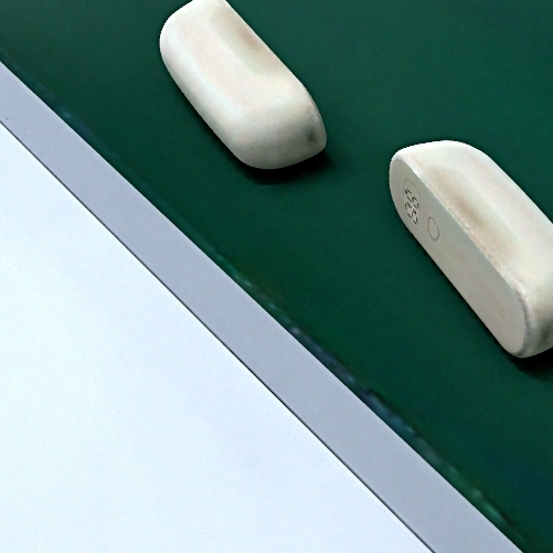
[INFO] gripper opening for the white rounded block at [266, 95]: 4.3 centimetres.
